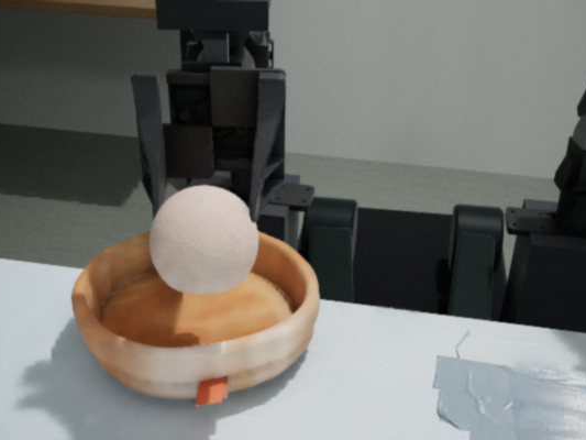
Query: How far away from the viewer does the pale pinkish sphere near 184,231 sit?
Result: Somewhere near 0.57 metres.
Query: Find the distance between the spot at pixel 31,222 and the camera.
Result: Roughly 2.45 metres.
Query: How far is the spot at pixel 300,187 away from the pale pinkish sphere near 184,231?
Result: They're about 0.68 metres apart.
